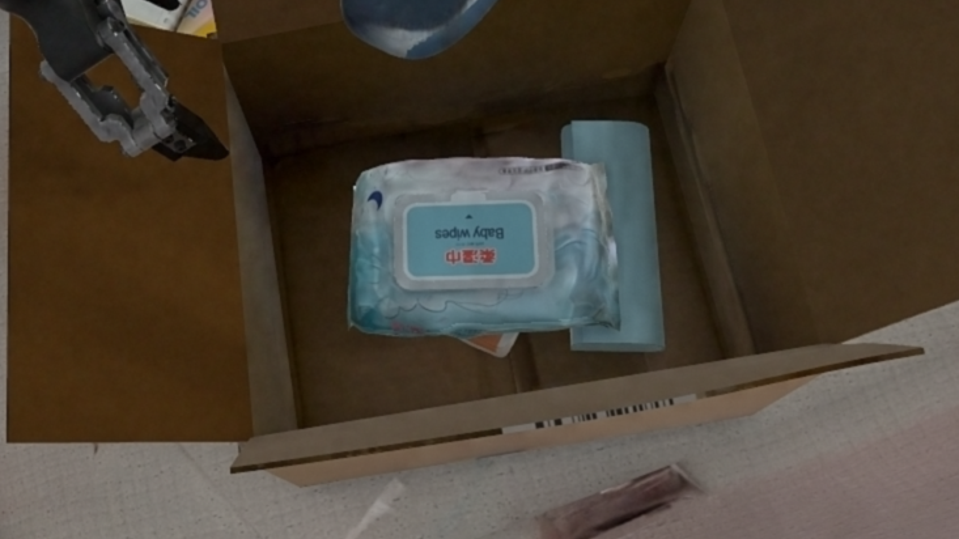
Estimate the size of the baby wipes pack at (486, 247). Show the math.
Physical size ≈ 16.7 cm
Edges: (350, 247), (616, 247)
Size in pixels = 616 - 350 = 266 px
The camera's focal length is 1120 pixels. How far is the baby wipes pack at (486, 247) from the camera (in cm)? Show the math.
Distance = focal length · physical size / size in pixels = 1120 · 16.7 / 266 = 70.3 cm
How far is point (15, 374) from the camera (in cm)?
52.3
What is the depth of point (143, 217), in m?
0.580
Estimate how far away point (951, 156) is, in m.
0.506
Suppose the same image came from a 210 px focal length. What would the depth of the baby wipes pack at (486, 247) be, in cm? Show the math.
Distance = focal length · physical size / size in pixels = 210 · 16.7 / 266 = 13.2 cm
